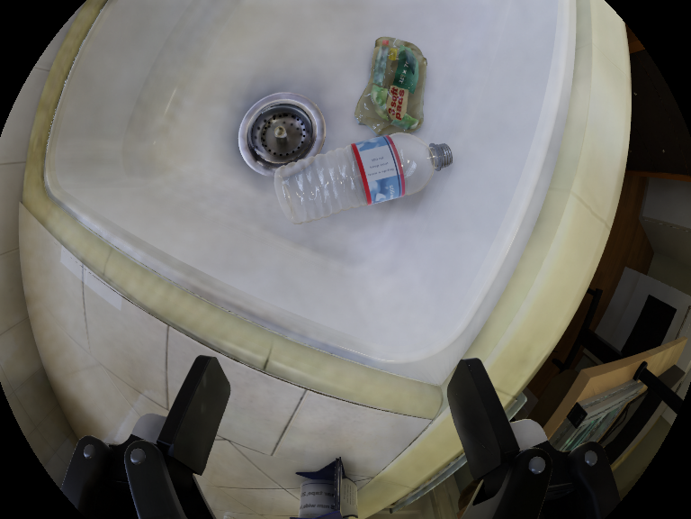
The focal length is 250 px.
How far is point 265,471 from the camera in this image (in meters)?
0.187

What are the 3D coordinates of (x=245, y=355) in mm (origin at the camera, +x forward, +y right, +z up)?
(150, -66, -63)

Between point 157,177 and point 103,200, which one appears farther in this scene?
point 157,177

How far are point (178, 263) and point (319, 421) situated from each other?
16.0 cm

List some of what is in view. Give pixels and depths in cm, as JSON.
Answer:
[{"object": "sink drain strainer", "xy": [281, 124], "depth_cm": 28.9}, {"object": "clear plastic container", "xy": [299, 201], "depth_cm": 23.4}]

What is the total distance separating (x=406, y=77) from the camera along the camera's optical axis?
236 mm

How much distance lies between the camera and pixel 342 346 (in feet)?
0.563

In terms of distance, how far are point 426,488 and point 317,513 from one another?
404 millimetres

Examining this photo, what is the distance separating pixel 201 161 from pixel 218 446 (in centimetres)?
33.6

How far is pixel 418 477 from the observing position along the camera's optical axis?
0.602ft

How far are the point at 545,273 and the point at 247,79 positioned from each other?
37.7cm

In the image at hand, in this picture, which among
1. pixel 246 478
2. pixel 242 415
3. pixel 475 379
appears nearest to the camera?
pixel 475 379

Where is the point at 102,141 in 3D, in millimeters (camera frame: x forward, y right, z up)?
(187, -308, 150)

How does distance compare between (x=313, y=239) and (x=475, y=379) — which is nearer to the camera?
(x=475, y=379)

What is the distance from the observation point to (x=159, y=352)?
0.484ft

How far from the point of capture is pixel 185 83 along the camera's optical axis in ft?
0.802

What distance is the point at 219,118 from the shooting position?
0.266 metres

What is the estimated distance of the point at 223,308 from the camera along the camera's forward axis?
0.532 feet
